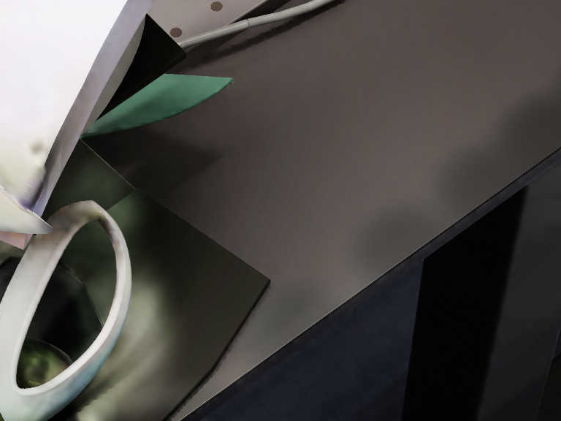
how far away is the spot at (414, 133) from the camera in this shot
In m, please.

Approximately 1.019 m

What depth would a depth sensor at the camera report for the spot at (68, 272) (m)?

Approximately 0.978 m

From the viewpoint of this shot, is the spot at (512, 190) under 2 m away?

Yes

